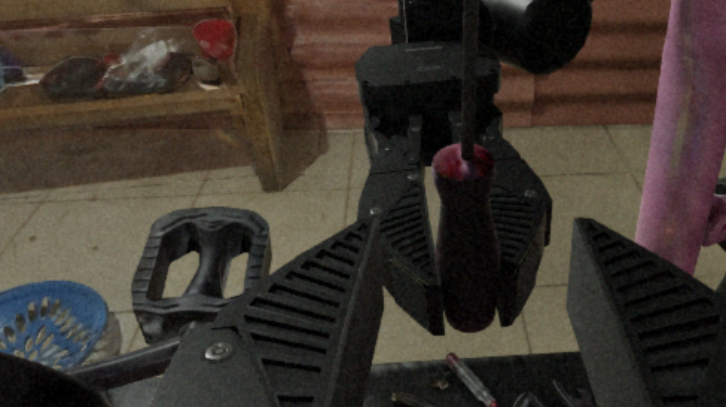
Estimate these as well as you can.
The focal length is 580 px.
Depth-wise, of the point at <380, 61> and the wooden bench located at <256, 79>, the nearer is the point at <380, 61>.
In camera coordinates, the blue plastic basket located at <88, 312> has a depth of 186.6cm.
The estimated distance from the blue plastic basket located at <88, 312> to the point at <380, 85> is 178.1cm.
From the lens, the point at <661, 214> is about 21.2cm away.
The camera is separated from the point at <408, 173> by 26.4cm.
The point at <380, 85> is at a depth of 30.4cm.
